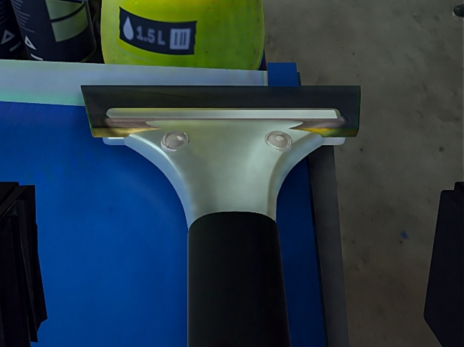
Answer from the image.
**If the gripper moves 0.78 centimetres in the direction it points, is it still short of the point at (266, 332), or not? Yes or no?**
Yes

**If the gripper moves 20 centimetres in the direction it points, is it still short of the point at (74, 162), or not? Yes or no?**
No

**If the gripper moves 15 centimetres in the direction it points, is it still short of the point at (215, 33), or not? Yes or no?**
Yes

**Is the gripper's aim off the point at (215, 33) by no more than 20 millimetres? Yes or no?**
Yes

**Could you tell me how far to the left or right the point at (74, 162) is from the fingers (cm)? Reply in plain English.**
The side offset from the fingertips to the point at (74, 162) works out to 5.5 centimetres to the left.

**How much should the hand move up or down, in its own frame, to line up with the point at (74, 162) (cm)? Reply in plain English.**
For the arm to point straight at the point at (74, 162), its up/down shift in the gripper's frame is 2.3 centimetres down.

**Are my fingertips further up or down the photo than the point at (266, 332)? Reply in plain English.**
The fingertips are further up in the photo.

